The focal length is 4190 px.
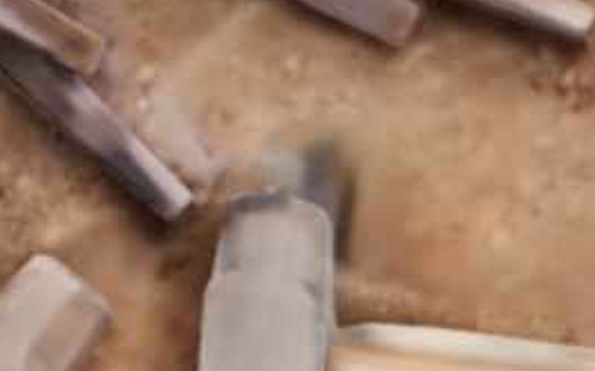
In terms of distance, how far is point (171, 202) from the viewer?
1.43 meters

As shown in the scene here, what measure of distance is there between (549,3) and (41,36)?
174 millimetres

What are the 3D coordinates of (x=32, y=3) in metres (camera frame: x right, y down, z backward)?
(-0.091, -0.063, -1.440)

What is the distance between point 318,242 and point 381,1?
0.318 feet

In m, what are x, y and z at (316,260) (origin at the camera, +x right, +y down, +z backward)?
(0.006, 0.025, -1.401)

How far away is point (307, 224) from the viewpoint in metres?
1.40

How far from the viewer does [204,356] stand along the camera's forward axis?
138.7 cm

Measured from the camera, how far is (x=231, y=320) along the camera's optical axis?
1389mm

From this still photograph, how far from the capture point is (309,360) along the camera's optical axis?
4.529ft

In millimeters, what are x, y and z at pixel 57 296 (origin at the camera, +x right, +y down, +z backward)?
(-81, 37, -1404)

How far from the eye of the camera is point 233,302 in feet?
4.56

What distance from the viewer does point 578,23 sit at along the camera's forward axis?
1.43 m

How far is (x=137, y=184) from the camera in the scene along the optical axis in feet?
4.71

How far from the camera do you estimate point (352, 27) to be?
1.46 m
